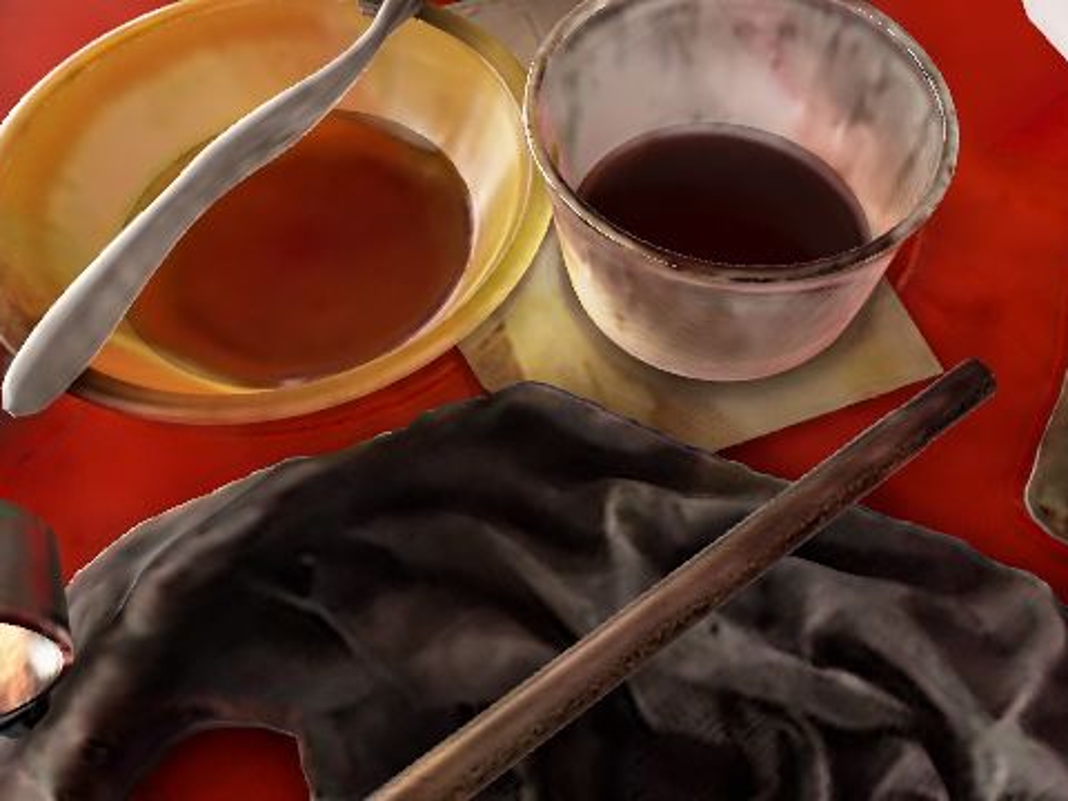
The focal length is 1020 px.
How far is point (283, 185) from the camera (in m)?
0.31
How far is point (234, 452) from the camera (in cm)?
27.7
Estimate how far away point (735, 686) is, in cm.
24.1
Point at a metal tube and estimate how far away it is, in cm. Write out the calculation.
Position in the image: (628, 637)
Edges: (669, 574), (703, 619)
Span in the image = sqrt((703 - 669)**2 + (619 - 574)**2) = 56 px
Actual span ~ 1.2 cm
Distance from the camera = focal length * actual span / span in the image = 1020 * 1.2 / 56 = 21.9 cm
